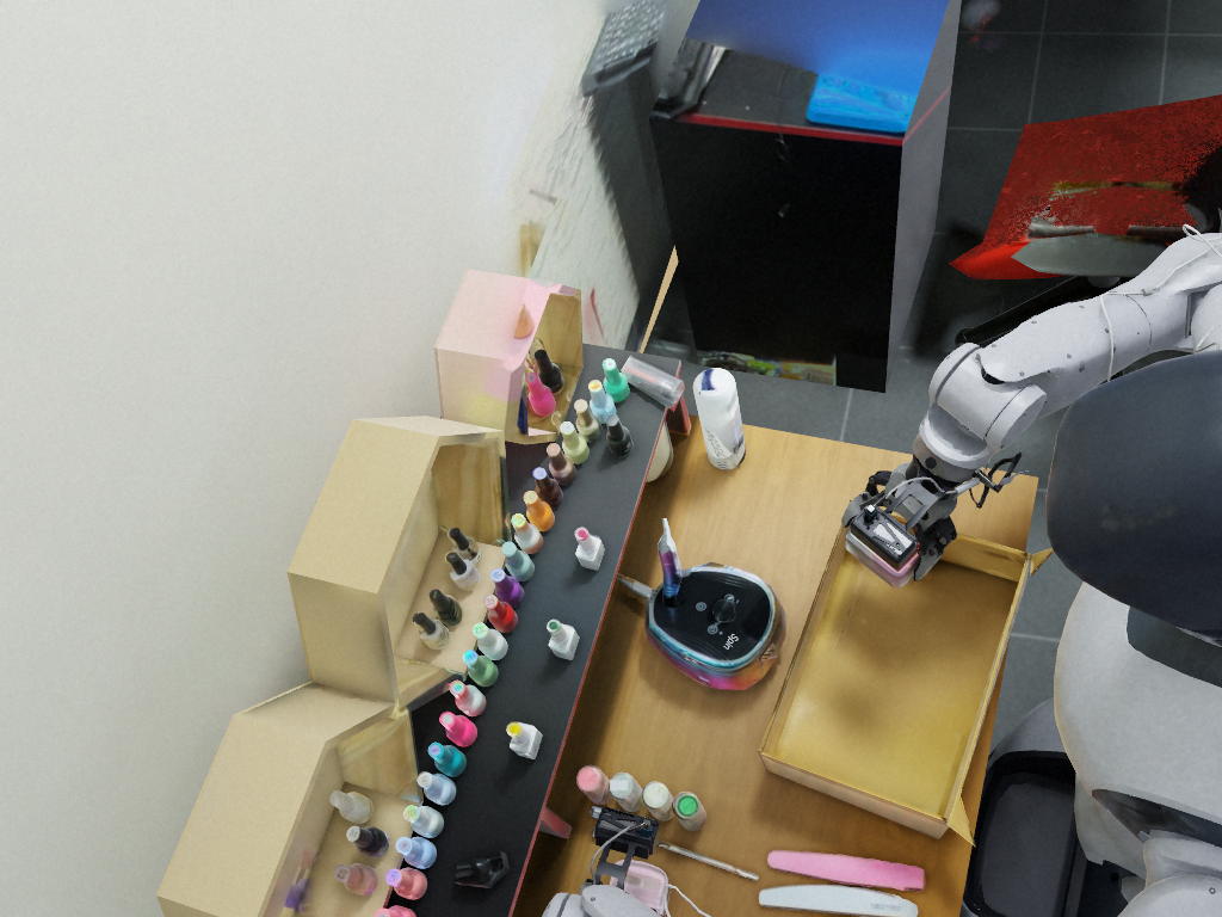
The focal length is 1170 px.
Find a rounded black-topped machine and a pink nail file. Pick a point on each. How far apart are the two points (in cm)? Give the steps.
Rounded black-topped machine: at (735, 619), depth ≈ 142.9 cm
Pink nail file: at (861, 877), depth ≈ 135.6 cm
Difference in the image plane ≈ 32.1 cm
Depth difference = 142.9 − 135.6 = 7.3 cm
Straight-line distance = √(difference in the image plane² + depth difference²) = √(32.1² + 7.3²) = 32.9 cm
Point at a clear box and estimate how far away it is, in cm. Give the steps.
Position in the image: (647, 383)
Opposite edges: (625, 362), (680, 397)
Span in pixels = √((680 − 625)² + (397 − 362)²) = 65 px
True span ≈ 8.7 cm
Depth = focal length × true span ÷ span in pixels = 1170 × 8.7 ÷ 65 = 156.6 cm
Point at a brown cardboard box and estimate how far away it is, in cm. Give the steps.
Position in the image: (912, 666)
Opposite edges: (798, 642), (991, 692)
Span in pixels = √((991 − 798)² + (692 − 642)²) = 199 px
True span ≈ 22.9 cm
Depth = focal length × true span ÷ span in pixels = 1170 × 22.9 ÷ 199 = 134.6 cm
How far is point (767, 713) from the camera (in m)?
1.46
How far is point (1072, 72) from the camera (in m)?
2.85
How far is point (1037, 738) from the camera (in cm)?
186.6
